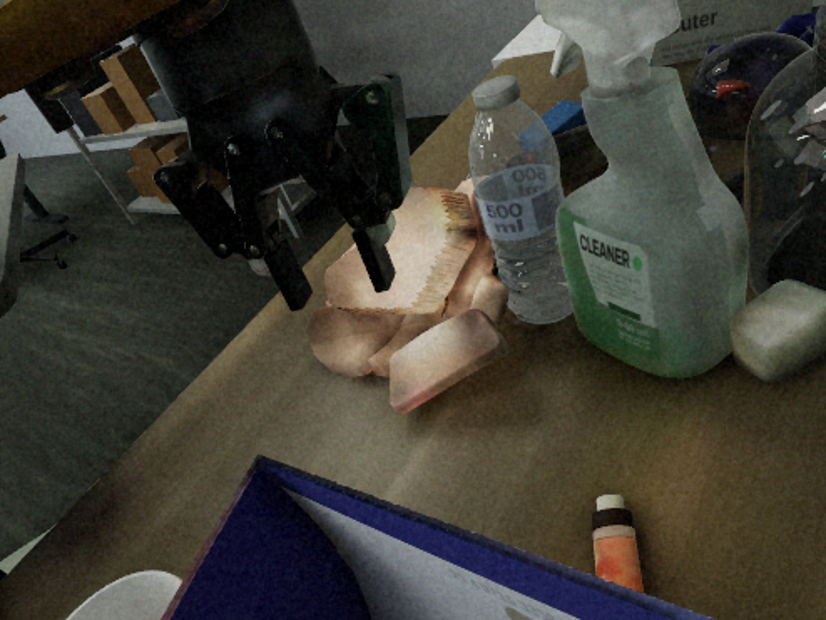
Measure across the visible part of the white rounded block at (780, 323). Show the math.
Actual size ≈ 5.1 cm
Opposite edges: (760, 295), (808, 362)
Size in the image = √((808 − 760)² + (362 − 295)²) = 82 px
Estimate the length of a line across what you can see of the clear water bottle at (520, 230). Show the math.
Actual size ≈ 19.8 cm
Opposite edges: (499, 76), (534, 323)
Size in the image = √((534 − 499)² + (323 − 76)²) = 249 px
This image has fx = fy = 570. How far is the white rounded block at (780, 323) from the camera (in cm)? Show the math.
Depth = focal length × actual size / size in the image = 570 × 5.1 / 82 = 35.5 cm
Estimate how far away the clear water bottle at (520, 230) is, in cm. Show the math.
Depth = focal length × actual size / size in the image = 570 × 19.8 / 249 = 45.3 cm
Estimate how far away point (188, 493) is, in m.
0.493
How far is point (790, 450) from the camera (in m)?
0.334
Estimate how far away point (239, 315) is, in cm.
208.8
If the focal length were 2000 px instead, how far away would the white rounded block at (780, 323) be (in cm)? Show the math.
Depth = focal length × actual size / size in the image = 2000 × 5.1 / 82 = 124.4 cm
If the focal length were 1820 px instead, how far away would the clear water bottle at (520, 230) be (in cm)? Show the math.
Depth = focal length × actual size / size in the image = 1820 × 19.8 / 249 = 144.7 cm
